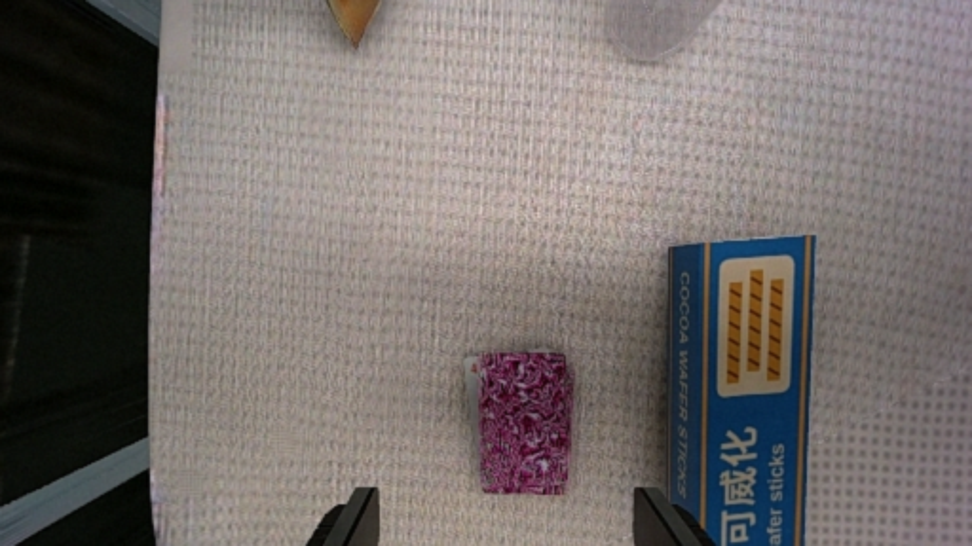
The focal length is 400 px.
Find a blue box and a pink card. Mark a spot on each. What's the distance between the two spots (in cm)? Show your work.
Blue box: pixel (754, 393), depth ~ 22.3 cm
Pink card: pixel (505, 423), depth ~ 25.9 cm
Difference across the image ~ 14.1 cm
Depth difference = 25.9 - 22.3 = 3.6 cm
Straight-line distance = sqrt(difference across the image**2 + depth difference**2) = sqrt(14.1**2 + 3.6**2) = 14.6 cm
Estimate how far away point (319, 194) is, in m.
0.266
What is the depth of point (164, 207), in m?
0.269
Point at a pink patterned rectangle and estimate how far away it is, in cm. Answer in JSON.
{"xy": [553, 491], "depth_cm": 26.4}
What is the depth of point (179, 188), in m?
0.268
